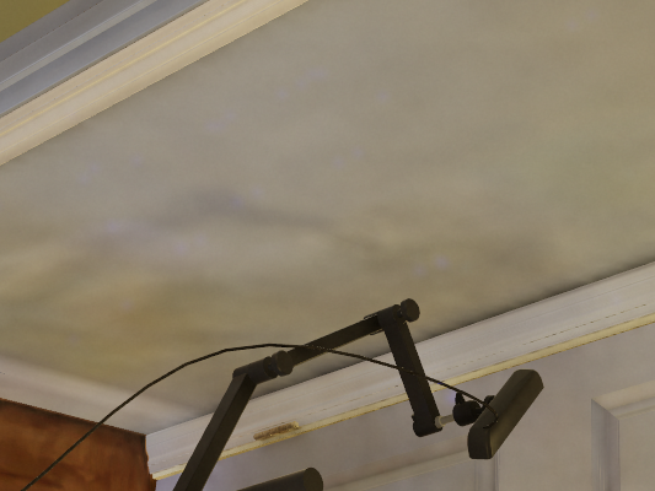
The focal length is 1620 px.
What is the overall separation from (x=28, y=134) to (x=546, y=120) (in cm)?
64.1

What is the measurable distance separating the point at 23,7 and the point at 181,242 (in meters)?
0.419

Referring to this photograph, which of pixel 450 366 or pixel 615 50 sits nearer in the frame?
pixel 615 50

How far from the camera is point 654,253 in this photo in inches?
95.66

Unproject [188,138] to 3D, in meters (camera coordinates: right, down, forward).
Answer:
(-0.174, -0.135, 2.023)

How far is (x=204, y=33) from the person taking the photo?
1.782m

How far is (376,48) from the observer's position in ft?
6.048

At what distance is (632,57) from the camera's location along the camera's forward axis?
188.7cm

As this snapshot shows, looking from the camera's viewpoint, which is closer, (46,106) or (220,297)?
(46,106)

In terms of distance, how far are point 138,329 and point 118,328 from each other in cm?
3.2

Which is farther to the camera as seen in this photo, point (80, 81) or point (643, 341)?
point (643, 341)

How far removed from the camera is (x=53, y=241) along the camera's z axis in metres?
2.291

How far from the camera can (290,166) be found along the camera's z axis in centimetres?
210.8

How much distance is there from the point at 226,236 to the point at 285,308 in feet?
0.984

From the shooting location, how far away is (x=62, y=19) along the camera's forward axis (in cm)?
190.7

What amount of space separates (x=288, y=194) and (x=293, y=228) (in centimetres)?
11.3

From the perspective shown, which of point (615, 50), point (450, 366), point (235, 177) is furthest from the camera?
point (450, 366)

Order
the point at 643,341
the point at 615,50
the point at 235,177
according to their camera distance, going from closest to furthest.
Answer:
the point at 615,50, the point at 235,177, the point at 643,341

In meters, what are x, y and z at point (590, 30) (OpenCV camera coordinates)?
(0.297, -0.244, 1.827)

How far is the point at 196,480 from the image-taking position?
1.719 metres

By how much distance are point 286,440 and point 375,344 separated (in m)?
0.286

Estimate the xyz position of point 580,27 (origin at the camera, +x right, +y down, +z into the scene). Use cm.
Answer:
(28.5, -24.6, 182.1)

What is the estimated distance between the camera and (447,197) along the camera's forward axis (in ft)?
7.267
